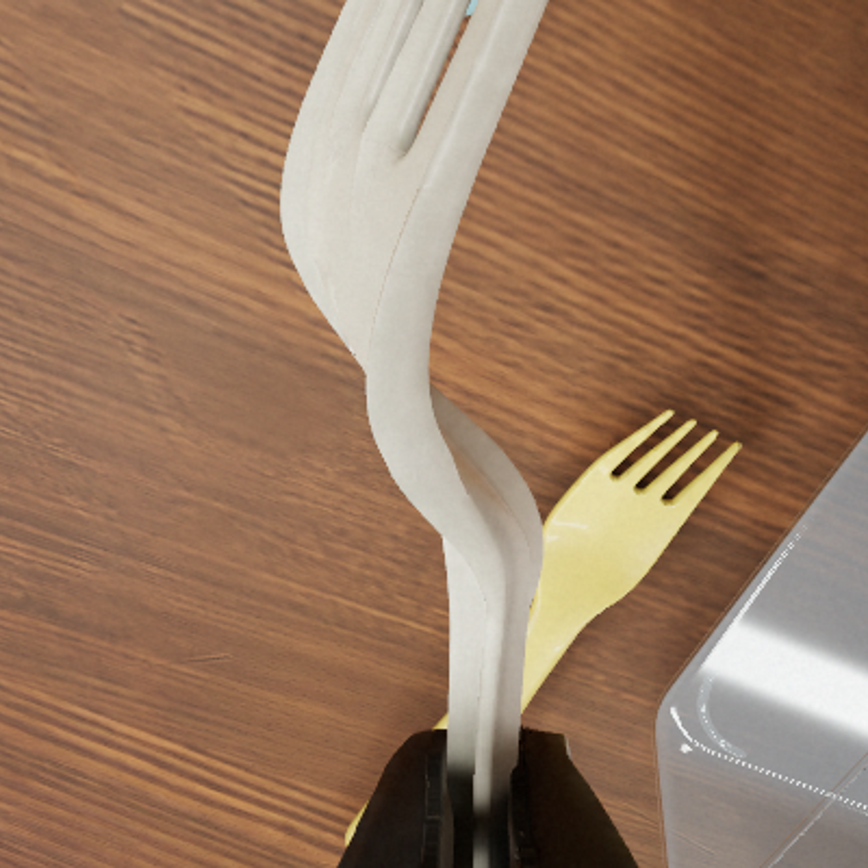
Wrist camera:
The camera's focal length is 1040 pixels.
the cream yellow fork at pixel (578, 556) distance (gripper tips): 13 centimetres
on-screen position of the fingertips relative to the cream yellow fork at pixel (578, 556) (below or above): below
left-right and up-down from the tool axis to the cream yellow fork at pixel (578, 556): right by 2 centimetres, then down by 5 centimetres
